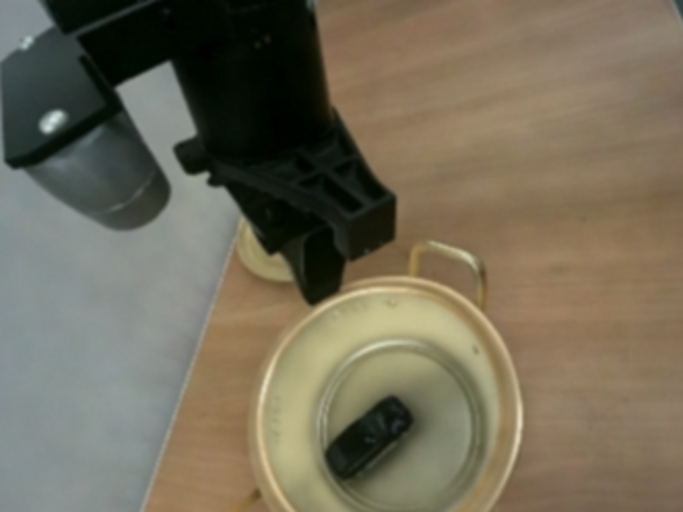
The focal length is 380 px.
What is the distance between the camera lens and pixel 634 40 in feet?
1.302

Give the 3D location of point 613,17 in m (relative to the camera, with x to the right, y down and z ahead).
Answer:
(0.278, -0.239, 0.426)

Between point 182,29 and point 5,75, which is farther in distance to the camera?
point 5,75

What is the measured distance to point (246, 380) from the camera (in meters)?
0.332

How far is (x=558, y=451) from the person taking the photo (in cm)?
22.3

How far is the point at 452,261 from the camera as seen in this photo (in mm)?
328

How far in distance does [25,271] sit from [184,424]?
0.178 meters

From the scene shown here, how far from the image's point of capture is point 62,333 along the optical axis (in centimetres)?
26.2

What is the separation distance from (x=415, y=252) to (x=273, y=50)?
0.474ft

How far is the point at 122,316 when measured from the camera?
0.306 m

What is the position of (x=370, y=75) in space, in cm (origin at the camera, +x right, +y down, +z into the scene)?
(3.8, -23.4, 53.8)

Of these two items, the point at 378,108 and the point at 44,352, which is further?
the point at 378,108

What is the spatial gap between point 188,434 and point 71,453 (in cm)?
9.0

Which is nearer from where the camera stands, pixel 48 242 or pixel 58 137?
pixel 58 137

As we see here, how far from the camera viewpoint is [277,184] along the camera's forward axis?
0.457 feet

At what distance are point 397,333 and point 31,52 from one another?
0.256 metres

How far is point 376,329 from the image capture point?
292 mm
